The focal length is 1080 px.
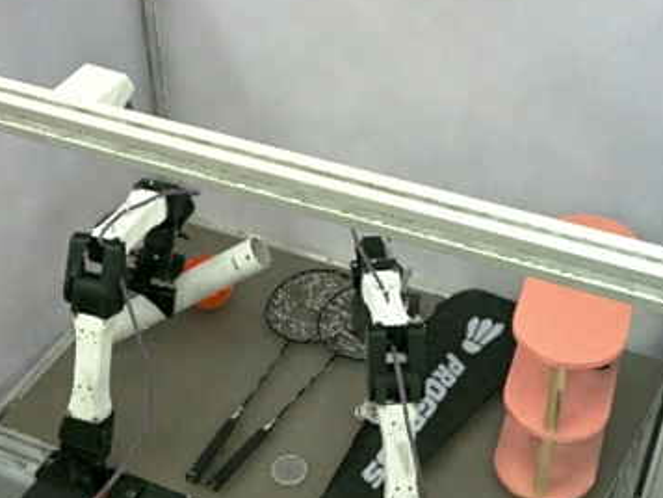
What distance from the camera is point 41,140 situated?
111.0cm

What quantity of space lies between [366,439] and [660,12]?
93.3cm

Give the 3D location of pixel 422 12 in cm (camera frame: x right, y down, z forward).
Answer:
(17.2, -44.6, 205.1)

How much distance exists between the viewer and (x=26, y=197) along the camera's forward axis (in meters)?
2.111

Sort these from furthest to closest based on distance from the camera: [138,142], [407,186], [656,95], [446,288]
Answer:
[446,288], [656,95], [138,142], [407,186]

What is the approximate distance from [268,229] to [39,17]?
2.515ft

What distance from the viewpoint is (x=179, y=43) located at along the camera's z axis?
7.696 ft

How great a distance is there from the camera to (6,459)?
79.54 inches

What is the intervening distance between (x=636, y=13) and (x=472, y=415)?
79.7cm

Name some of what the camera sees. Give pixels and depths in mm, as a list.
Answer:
- white shuttlecock tube (207, 277): 2084 mm
- pink tiered shelf (558, 437): 1820 mm

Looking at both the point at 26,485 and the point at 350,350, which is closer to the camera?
the point at 26,485

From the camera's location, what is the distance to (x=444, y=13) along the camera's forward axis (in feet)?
6.669

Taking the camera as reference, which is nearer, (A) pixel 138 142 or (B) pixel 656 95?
(A) pixel 138 142

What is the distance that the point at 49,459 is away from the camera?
1.999 metres

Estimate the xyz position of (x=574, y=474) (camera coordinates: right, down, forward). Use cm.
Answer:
(44.4, 41.2, 196.6)

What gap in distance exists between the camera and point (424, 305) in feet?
7.781

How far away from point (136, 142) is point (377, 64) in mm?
1170

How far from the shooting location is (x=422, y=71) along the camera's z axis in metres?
2.125
